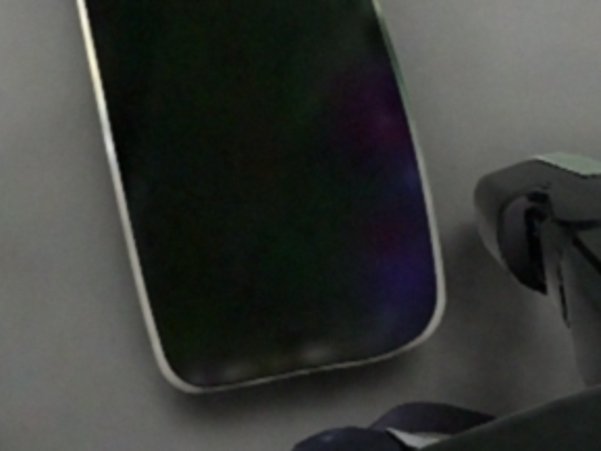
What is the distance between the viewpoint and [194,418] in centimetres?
14.0

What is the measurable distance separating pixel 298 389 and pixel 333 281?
3.5cm

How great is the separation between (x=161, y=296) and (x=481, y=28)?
9.3cm

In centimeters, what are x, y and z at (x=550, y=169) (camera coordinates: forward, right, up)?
(11.7, 3.9, 0.9)

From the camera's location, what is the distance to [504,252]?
0.110 m

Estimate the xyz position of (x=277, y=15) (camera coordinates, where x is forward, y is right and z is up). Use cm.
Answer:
(12.3, -0.4, 3.7)

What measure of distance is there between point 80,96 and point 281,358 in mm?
73

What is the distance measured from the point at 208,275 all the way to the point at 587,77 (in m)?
0.096

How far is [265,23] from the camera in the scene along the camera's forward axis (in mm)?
123

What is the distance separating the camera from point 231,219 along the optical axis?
0.385 ft

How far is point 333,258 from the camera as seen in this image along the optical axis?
0.388 ft

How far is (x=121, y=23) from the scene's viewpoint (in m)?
0.120

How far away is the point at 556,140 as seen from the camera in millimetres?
155

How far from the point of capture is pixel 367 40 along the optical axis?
0.407 feet

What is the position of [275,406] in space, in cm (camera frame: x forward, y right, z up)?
(14.2, -0.5, -3.6)

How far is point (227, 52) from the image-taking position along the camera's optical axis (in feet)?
0.398
